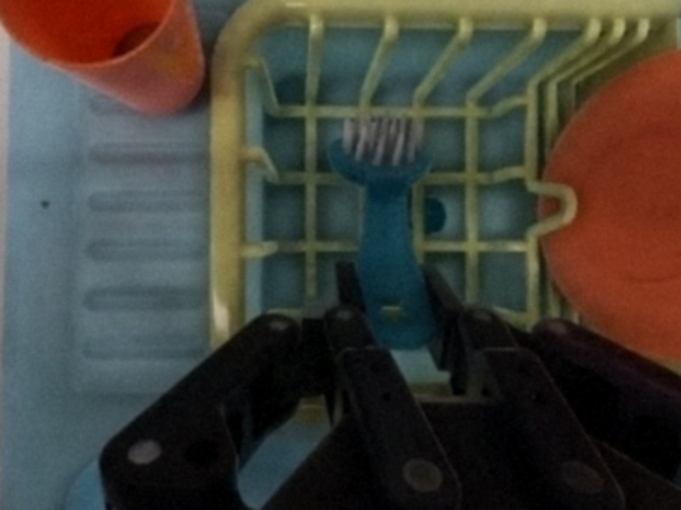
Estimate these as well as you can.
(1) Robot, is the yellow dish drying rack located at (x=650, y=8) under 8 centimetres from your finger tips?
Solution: nope
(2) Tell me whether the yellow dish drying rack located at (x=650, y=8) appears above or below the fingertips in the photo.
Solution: above
